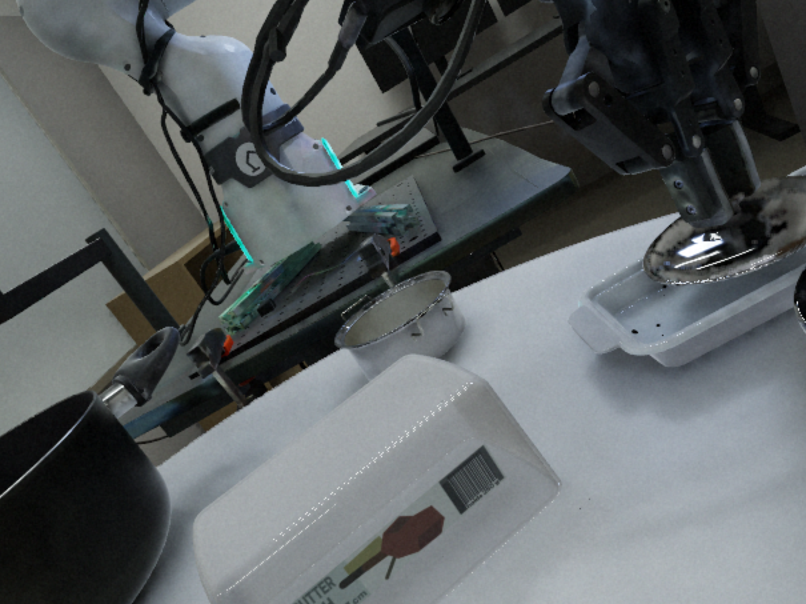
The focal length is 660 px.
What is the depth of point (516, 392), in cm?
36.8
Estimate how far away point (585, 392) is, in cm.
33.1
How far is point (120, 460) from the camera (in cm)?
41.1
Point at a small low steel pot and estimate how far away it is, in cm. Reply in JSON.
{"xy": [399, 310], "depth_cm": 54.0}
